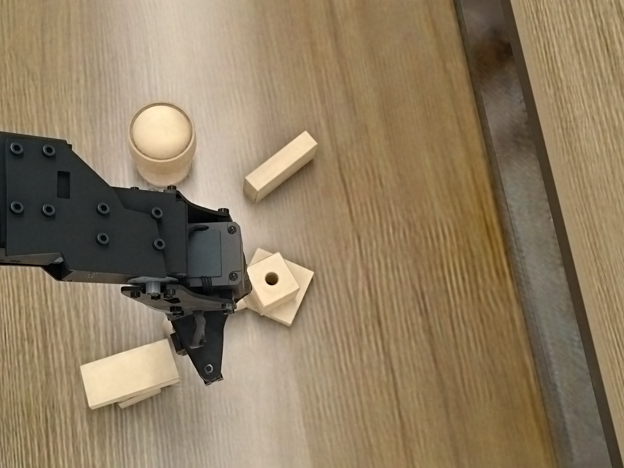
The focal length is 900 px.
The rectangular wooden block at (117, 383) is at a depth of 58.3 centimeters.
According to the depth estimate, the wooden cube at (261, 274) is 62.2 centimeters from the camera.
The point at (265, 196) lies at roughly 68.0 centimeters from the camera.
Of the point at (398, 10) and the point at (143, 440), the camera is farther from the point at (398, 10).
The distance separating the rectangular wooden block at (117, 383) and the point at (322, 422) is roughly 14.9 centimeters.
